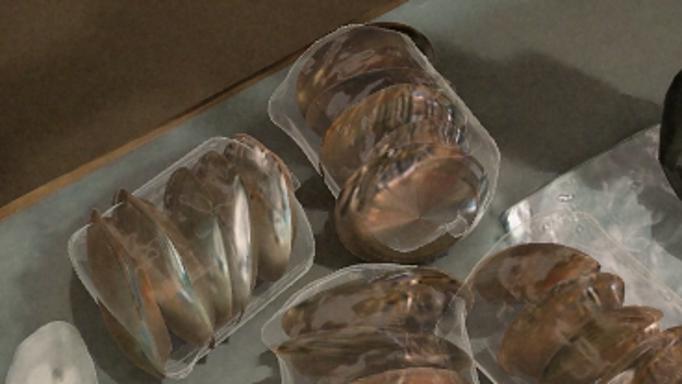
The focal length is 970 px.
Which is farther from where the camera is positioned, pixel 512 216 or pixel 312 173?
pixel 312 173

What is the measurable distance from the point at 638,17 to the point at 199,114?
0.356 m

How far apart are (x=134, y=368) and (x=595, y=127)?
0.362 meters

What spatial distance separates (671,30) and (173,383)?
0.457 m

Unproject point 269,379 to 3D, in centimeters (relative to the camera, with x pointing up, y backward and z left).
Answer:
(-11.6, -61.3, 4.4)

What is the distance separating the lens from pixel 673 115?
609 millimetres

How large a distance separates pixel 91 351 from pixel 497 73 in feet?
1.181

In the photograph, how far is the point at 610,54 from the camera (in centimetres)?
74.3

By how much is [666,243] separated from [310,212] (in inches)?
9.42

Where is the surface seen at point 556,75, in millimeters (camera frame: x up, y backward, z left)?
(89, -738, -165)

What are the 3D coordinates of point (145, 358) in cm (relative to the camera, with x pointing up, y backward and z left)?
(-9.7, -57.1, 11.4)

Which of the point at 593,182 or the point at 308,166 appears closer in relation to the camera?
the point at 593,182

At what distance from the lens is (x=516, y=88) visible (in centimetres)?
73.5

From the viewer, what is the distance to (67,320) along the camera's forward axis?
66.0 cm

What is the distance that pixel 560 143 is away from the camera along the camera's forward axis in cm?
69.6

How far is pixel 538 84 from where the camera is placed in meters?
0.734

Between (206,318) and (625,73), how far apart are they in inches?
14.61

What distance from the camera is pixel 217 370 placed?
2.039 feet

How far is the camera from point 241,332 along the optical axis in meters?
0.636

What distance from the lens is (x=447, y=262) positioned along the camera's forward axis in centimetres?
64.8
